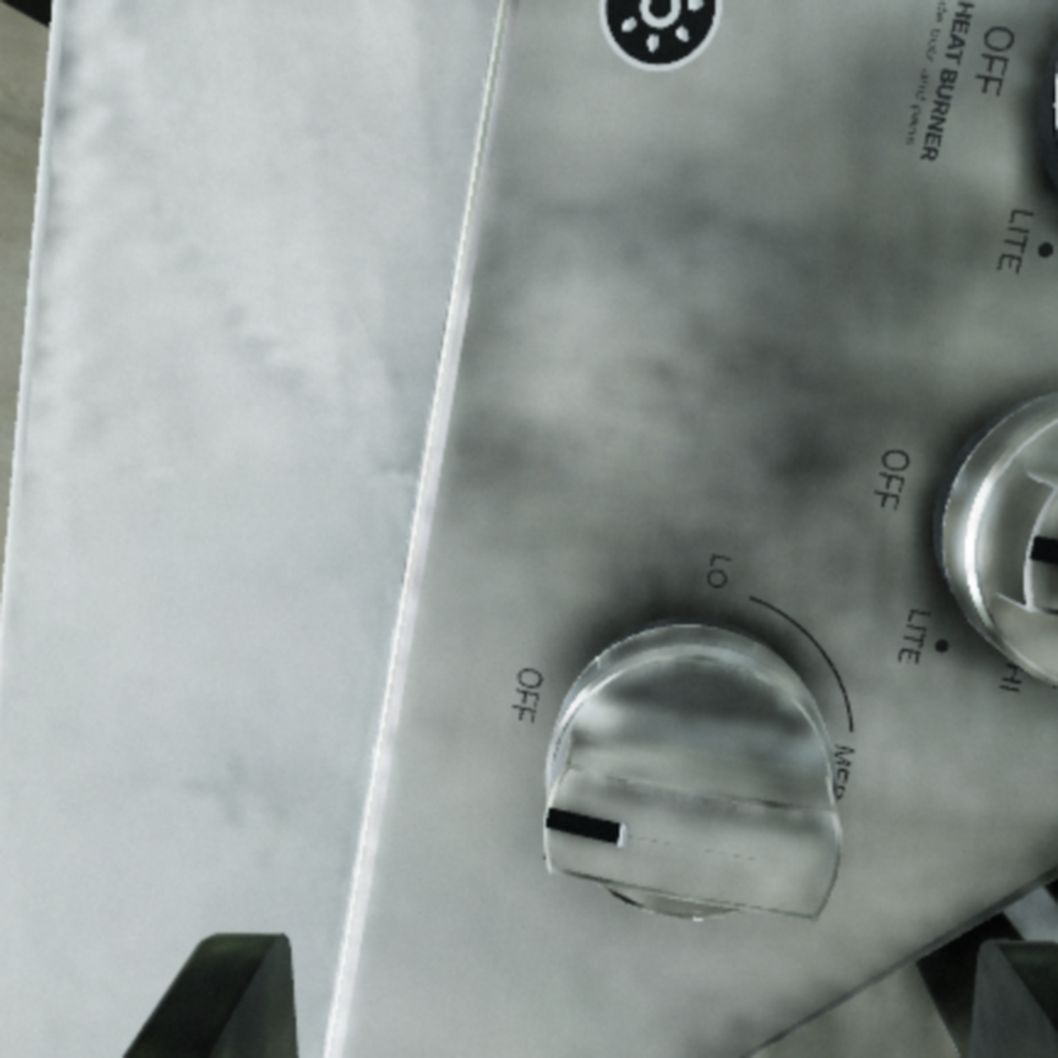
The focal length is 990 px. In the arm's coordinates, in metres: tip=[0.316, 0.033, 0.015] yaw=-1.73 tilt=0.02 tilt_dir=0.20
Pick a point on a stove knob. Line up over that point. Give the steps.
Stove knob: pixel (740, 819)
Spot straight below the gripper: (619, 827)
Offset right in the image ≈ 0.016 m
Offset up in the image ≈ 0.002 m
Image right, in the arm's axes = (cos(yaw), sin(yaw)) = (cos(-1.73), sin(-1.73)) = (-0.159, -0.987)
Image up, in the arm's axes = (-sin(yaw), cos(yaw)) = (0.987, -0.159)
Move = offset right * image right + offset up * image up = 0.016 * (-0.159, -0.987) + 0.002 * (0.987, -0.159) = (-0.001, -0.016) m
New position = tip + move = (0.316, 0.033) + (-0.001, -0.016) = (0.315, 0.017) m
Length of the move = sqrt((-0.001)^2 + (-0.016)^2) = 0.016 m
Lined up to begin with (within 0.02 m)? 0.016 < 0.02, so yes
